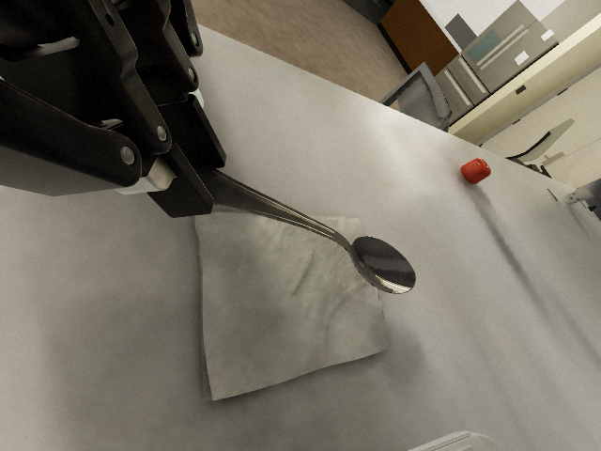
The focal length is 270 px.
Estimate the camera's range to point (x=564, y=230).
[A] 67.6 cm
[B] 111.5 cm

[B]

Of point (x=180, y=53) and point (x=68, y=145), which lies nearer to the camera?
[A] point (x=68, y=145)
[B] point (x=180, y=53)

[A]

Quick one: depth of point (x=440, y=244)?
[A] 19.2 cm
[B] 40.6 cm

[B]

Work out how far point (x=440, y=244) is from point (x=27, y=318).
[A] 44.0 cm
[B] 121.7 cm
[C] 202.4 cm
[D] 73.2 cm

[A]

Is point (x=123, y=247) farther from the camera than point (x=27, y=318), or is it the other way around?
[A] point (x=123, y=247)
[B] point (x=27, y=318)

[A]

Depth of point (x=132, y=330) from the viewer?
[A] 10.3 cm
[B] 14.6 cm

[B]

